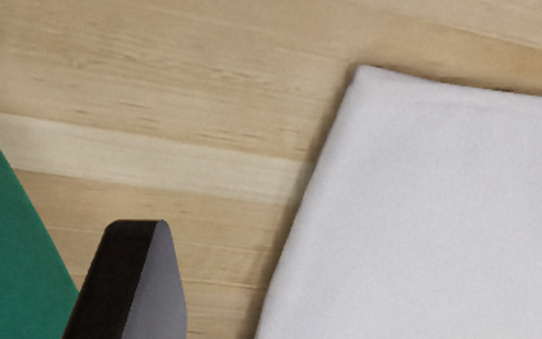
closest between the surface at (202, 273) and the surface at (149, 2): the surface at (149, 2)
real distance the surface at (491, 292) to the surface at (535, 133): 10 cm
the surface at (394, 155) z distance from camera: 36 cm
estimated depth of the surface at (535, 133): 36 cm
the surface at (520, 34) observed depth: 34 cm
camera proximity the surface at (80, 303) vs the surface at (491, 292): the surface at (80, 303)
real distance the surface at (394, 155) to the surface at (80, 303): 27 cm
